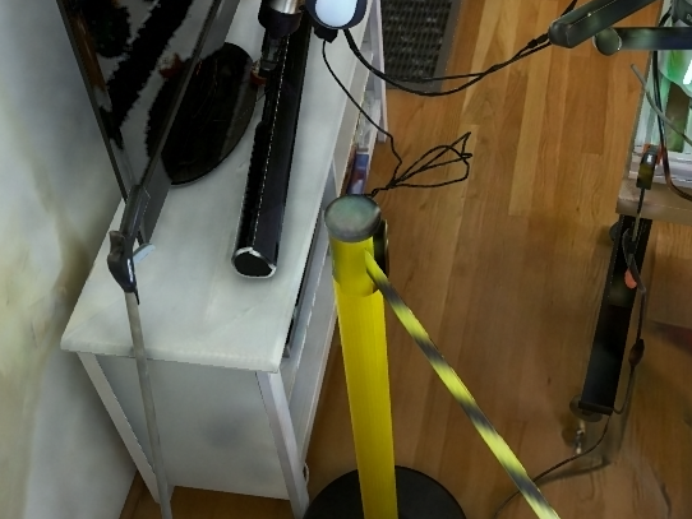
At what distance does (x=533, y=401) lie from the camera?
2.134 m

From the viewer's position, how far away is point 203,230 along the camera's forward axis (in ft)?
5.548

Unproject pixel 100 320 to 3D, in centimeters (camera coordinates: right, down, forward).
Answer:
(-40.2, 10.0, 158.2)

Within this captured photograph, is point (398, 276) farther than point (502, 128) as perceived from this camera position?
No

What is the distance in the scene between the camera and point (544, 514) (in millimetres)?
948

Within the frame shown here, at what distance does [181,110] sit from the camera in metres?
1.734

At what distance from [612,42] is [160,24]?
31.22 inches

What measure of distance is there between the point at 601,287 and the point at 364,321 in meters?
1.206

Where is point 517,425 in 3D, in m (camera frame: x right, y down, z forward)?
(0.376, 0.363, 2.098)

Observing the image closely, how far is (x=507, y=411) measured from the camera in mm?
2122

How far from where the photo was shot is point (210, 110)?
73.72 inches

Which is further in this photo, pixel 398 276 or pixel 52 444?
pixel 398 276

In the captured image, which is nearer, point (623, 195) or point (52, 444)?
point (623, 195)

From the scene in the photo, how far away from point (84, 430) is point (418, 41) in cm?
168.9

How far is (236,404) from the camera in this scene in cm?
165.6

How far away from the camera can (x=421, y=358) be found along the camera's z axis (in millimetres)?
2227

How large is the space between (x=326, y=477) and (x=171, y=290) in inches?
25.82

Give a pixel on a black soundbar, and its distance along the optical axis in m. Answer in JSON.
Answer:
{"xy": [261, 186], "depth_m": 1.631}
